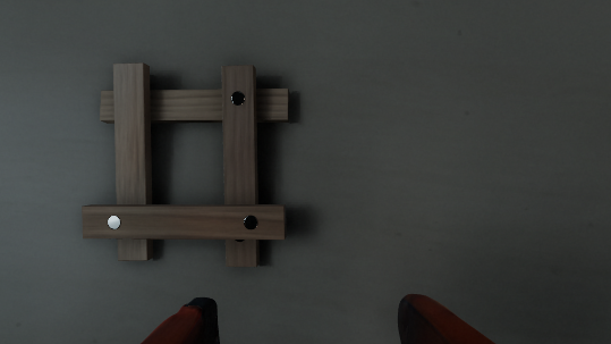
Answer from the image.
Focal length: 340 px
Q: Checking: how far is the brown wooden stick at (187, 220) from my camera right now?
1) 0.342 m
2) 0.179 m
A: 2)
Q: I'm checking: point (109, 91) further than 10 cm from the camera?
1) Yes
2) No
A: 1)
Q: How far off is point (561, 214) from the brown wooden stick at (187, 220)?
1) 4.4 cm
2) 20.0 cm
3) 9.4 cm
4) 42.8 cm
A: 2)
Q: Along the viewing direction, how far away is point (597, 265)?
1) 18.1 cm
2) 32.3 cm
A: 1)
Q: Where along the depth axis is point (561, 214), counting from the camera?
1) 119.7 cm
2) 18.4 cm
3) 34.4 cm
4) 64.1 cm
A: 2)
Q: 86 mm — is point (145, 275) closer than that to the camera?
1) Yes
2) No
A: 2)
